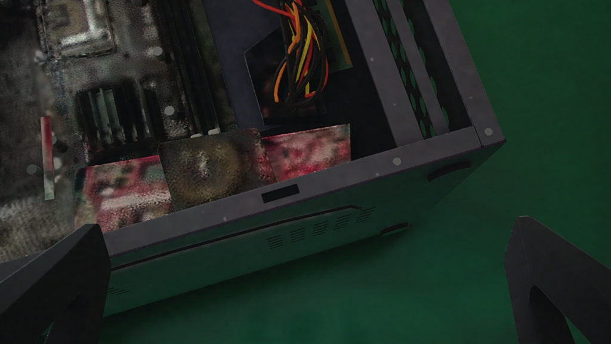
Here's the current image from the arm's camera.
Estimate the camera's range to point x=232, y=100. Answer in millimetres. Approximately 371 mm.
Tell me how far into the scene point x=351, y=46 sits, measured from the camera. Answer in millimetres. Approximately 381 mm.
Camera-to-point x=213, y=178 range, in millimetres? Approximately 312 mm.
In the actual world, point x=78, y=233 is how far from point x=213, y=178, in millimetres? Approximately 196 mm.
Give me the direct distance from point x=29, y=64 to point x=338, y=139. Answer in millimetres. Approximately 210 mm.
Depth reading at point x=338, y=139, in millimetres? Approximately 340 mm.
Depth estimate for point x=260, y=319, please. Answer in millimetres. Approximately 359 mm.
